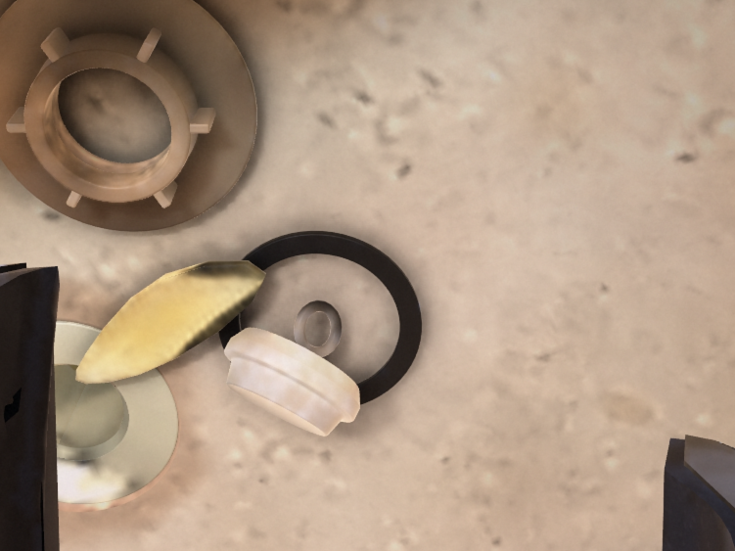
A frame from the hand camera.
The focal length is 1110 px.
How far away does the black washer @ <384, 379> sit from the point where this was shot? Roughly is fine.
about 27 cm
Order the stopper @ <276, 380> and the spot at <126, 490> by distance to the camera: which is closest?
the stopper @ <276, 380>
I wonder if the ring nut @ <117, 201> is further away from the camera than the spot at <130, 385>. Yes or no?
no
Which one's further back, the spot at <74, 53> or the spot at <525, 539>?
the spot at <525, 539>
